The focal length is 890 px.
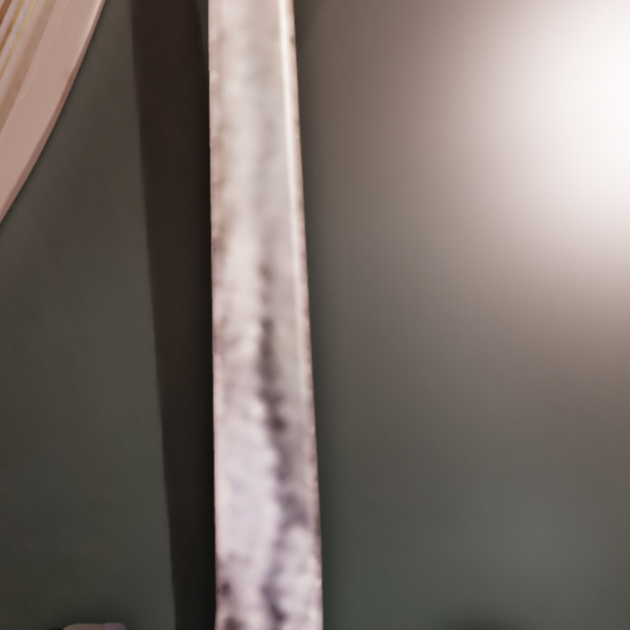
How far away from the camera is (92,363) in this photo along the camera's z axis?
0.312 ft

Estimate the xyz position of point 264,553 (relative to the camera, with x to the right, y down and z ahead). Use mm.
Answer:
(-5, 23, 83)

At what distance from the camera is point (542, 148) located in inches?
3.91

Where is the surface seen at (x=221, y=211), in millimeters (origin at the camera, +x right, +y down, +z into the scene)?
(-9, -9, 80)

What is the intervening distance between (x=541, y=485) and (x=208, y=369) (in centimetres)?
3.8

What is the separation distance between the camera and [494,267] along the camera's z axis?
0.322 feet

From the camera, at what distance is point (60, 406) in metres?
0.094

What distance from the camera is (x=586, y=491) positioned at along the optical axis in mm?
97

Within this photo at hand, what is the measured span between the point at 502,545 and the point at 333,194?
42 mm

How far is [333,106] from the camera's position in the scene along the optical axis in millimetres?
98

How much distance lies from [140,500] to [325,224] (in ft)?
0.119

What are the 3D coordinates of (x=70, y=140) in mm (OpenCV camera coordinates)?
(-27, -19, 96)

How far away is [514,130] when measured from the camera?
0.099 metres

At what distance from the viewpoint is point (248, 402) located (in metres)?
0.082

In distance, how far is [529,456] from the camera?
0.097 m
